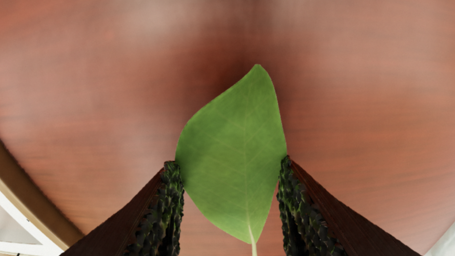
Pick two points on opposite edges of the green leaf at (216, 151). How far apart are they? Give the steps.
Actual size ≈ 4.0 cm
Opposite edges: (178, 141), (280, 170)
Apparent size = √((280 − 178)² + (170 − 141)²) = 106 px
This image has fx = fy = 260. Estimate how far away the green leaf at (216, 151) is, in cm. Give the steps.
Depth = focal length × actual size / apparent size = 260 × 4.0 / 106 = 9.8 cm
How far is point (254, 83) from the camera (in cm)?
7.2
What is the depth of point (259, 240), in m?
0.209
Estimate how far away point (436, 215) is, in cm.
20.5
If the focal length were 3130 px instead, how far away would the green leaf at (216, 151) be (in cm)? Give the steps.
Depth = focal length × actual size / apparent size = 3130 × 4.0 / 106 = 118.1 cm
